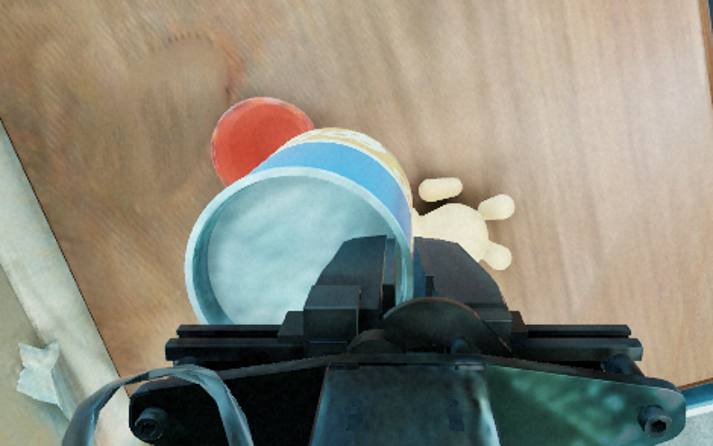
camera to pixel column 656, row 29 distance pls
A rough figure will do.
27 centimeters
need distance pixel column 351, row 246 to pixel column 505, row 443
A rough figure will do.
7 centimeters
distance from camera to pixel column 505, row 443? A rough figure will do.
11 centimeters
Out of pixel column 20, row 345 and pixel column 351, row 246, which one is the farther away?
pixel column 20, row 345
What's the distance between pixel column 656, row 29 and pixel column 20, row 345? A rough figure will do.
32 centimeters
What's the depth to pixel column 23, row 166? A rough figure will do.
30 centimeters
